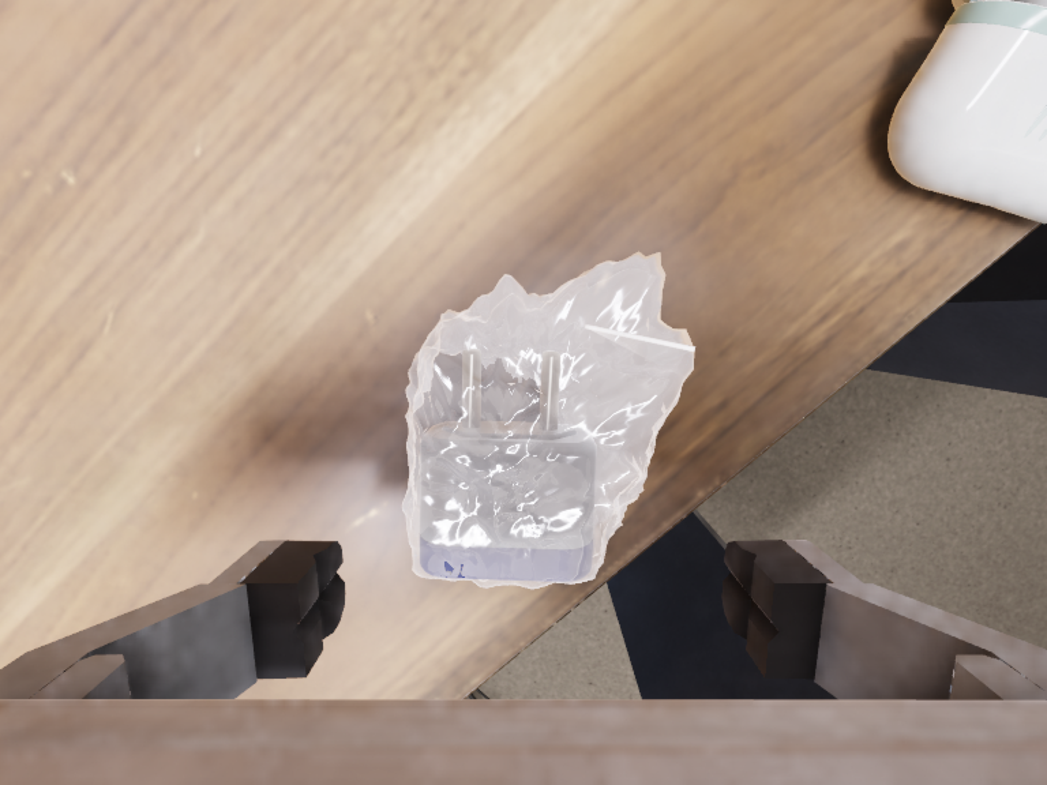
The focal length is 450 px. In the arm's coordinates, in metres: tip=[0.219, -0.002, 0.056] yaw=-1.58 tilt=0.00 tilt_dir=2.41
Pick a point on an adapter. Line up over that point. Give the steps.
Adapter: pixel (559, 477)
Where the gripper would land: (532, 547)
Gap right in the image ≈ 0.006 m
Gap up in the image ≈ 0.016 m
Image right, in the arm's axes = (cos(yaw), sin(yaw)) = (cos(-1.58), sin(-1.58)) = (-0.009, -1.000)
Image up, in the arm's axes = (-sin(yaw), cos(yaw)) = (1.000, -0.009)
Move = gap right × image right + gap up × image up = 0.006 × (-0.009, -1.000) + 0.016 × (1.000, -0.009) = (0.016, -0.006) m
Goal = tip + move = (0.219, -0.002) + (0.016, -0.006) = (0.235, -0.008) m
Distance to move = √(0.016² + (-0.006)²) = 0.017 m
Lined up before moving (within 0.02 m)? 0.017 < 0.02, so yes
